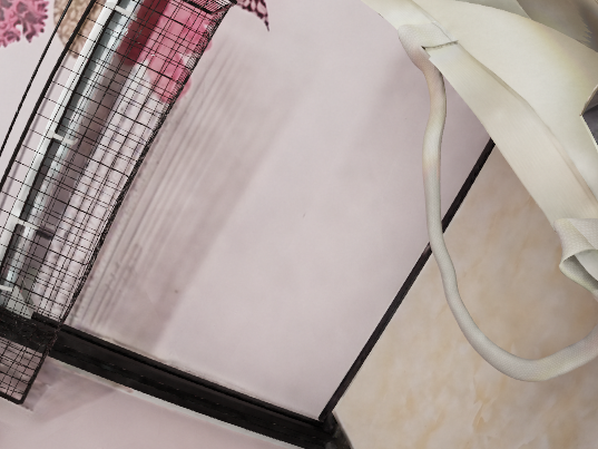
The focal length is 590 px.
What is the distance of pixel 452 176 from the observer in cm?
67.9

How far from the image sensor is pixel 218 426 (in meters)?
0.651

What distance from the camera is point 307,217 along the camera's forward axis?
2.140 ft

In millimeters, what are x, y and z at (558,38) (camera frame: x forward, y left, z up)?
(333, -162, 120)

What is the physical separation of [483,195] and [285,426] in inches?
13.83

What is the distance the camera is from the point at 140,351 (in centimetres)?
64.1

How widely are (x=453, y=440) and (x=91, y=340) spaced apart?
0.389m

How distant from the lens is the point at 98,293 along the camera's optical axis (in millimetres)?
611

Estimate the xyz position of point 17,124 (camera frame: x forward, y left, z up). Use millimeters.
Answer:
(544, 283, 108)

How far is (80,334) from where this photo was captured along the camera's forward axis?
1.956 feet

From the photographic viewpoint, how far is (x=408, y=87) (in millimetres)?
642

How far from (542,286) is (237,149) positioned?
33.5 cm

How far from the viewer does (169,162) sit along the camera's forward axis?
597 millimetres

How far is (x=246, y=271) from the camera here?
0.649 meters

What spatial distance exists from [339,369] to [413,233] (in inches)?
7.53

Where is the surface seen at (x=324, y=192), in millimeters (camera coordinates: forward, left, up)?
(651, -28, 36)

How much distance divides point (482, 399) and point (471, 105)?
0.279 metres
